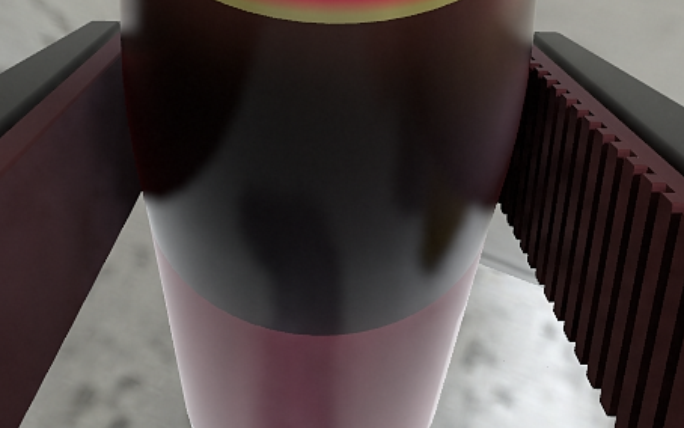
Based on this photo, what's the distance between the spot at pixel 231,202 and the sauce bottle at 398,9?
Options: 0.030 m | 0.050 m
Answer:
0.030 m
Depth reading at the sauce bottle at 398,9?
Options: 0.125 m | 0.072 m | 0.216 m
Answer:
0.072 m
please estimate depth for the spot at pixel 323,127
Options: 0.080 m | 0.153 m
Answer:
0.080 m
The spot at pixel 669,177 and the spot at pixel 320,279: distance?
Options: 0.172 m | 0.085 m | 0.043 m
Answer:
0.043 m
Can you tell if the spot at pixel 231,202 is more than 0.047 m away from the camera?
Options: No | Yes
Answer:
Yes
